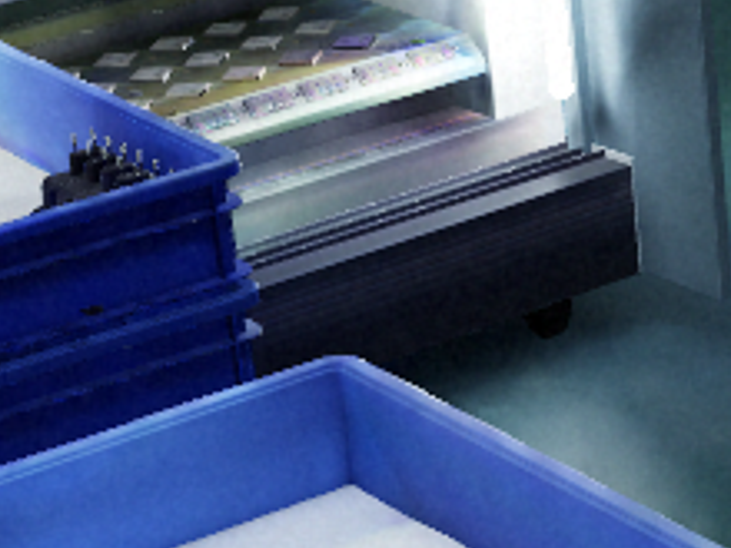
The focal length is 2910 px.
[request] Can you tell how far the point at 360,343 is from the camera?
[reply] 3.27 metres
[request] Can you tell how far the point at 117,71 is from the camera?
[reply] 3.46 metres
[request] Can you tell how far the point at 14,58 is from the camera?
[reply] 2.79 metres
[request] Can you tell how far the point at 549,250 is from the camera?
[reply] 3.38 metres
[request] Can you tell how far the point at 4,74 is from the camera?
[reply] 2.82 metres
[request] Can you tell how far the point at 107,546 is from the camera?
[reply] 2.23 metres
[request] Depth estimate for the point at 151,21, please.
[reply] 3.58 metres
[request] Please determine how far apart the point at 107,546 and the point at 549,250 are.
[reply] 1.25 metres
